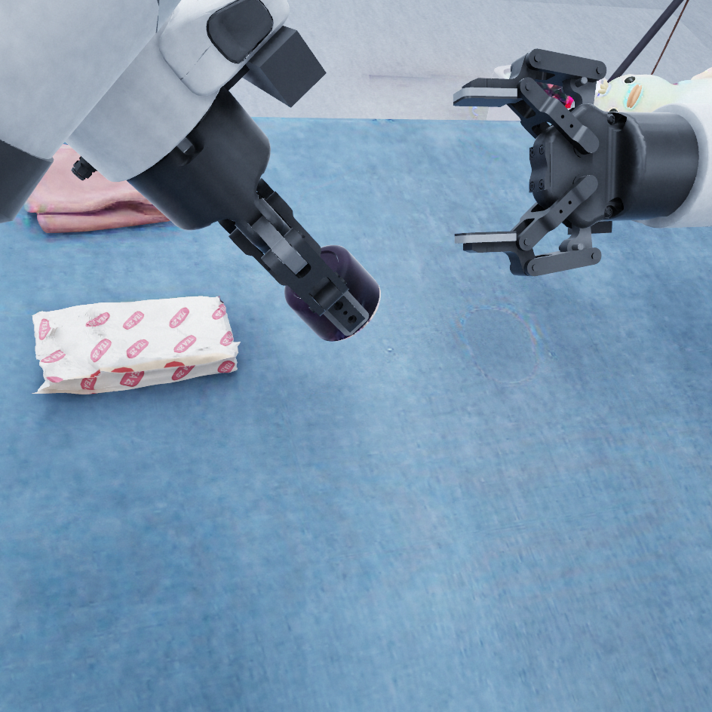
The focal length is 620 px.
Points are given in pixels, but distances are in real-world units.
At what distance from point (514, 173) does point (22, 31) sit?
689 mm

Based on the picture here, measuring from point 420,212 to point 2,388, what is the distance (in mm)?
456

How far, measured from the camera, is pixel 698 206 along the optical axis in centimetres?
43.9

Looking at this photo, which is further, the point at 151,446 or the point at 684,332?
the point at 684,332

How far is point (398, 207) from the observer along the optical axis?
70.6cm

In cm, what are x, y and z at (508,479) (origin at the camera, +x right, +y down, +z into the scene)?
(12.6, 10.2, 51.7)

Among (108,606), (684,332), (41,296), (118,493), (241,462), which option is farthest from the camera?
(684,332)

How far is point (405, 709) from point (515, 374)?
0.997ft

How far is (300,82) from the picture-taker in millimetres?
313

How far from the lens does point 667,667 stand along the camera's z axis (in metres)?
0.445

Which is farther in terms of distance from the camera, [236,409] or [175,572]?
[236,409]

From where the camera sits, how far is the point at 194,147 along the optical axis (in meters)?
0.321

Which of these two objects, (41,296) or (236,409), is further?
(41,296)

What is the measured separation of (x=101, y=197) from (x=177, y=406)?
9.61 inches

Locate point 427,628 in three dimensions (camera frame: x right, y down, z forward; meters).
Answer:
(0.050, 0.190, 0.434)

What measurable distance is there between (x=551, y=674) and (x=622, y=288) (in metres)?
0.417

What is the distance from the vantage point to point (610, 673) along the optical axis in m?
0.436

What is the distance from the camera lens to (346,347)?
574 millimetres

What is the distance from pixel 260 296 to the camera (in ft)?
1.949

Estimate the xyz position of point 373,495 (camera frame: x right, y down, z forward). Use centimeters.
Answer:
(1.4, 11.0, 48.8)

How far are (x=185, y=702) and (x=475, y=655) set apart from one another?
194 mm

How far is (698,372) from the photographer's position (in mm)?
624

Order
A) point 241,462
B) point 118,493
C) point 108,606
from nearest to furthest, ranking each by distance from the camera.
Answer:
1. point 108,606
2. point 118,493
3. point 241,462
